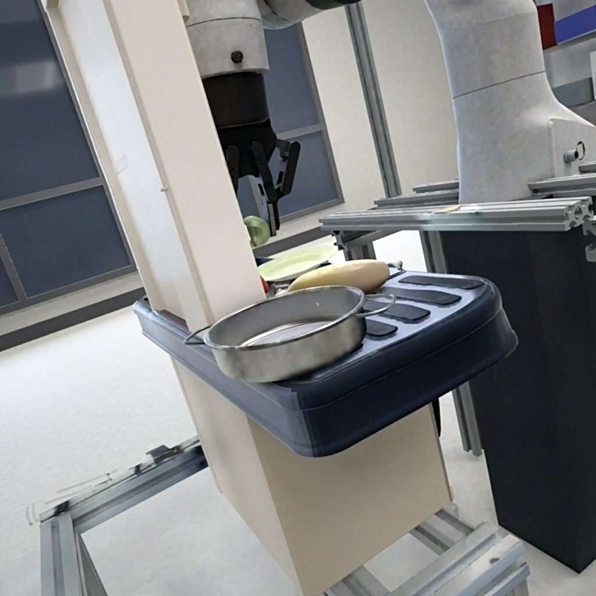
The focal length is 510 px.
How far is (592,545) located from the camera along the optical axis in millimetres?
722

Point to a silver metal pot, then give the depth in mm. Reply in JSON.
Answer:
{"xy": [338, 314], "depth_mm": 352}

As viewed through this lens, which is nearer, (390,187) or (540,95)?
(540,95)

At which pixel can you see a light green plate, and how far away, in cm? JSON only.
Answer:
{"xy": [277, 268], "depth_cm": 54.5}

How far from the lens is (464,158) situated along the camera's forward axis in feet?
2.138

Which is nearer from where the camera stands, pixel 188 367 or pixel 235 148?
pixel 188 367

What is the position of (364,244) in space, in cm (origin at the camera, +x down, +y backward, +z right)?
(-8.8, -82.5, 10.7)

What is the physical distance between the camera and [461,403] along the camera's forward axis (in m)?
1.004

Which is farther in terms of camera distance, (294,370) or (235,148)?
(235,148)

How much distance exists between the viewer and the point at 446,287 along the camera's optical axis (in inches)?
14.55

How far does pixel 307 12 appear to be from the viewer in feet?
1.729

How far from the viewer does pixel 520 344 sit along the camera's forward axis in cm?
66.0

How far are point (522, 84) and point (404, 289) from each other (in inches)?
14.23

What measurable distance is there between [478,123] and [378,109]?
225mm

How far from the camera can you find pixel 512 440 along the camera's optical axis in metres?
0.736

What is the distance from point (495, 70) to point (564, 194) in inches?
6.47

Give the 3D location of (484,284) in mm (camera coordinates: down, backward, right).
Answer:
(-9, -350, 129)

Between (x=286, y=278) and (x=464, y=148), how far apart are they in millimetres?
321

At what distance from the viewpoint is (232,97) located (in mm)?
507
